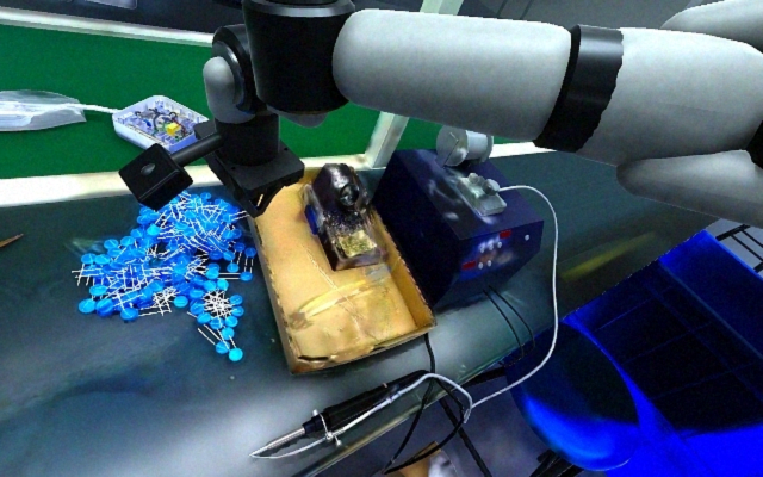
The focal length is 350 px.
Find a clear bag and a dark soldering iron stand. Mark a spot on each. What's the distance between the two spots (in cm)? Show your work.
Clear bag: pixel (23, 109), depth ≈ 44.7 cm
Dark soldering iron stand: pixel (336, 194), depth ≈ 49.1 cm
Difference in the image plane ≈ 40.6 cm
Depth difference = 49.1 − 44.7 = 4.4 cm
Distance = √(difference in the image plane² + depth difference²) = √(40.6² + 4.4²) = 40.8 cm
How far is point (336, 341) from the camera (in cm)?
41.3
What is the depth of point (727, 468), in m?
0.94
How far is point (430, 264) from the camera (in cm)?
46.8
